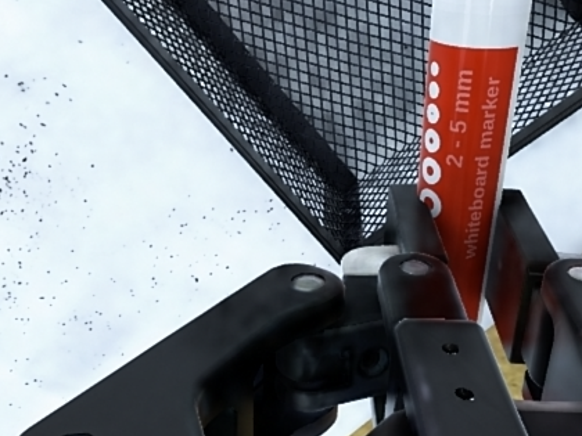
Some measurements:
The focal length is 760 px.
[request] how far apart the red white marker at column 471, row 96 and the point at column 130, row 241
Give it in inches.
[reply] about 6.9 in
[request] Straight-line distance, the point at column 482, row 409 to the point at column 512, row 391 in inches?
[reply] about 9.3 in
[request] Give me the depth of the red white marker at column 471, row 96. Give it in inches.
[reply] about 5.6 in
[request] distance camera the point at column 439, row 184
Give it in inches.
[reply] about 6.0 in
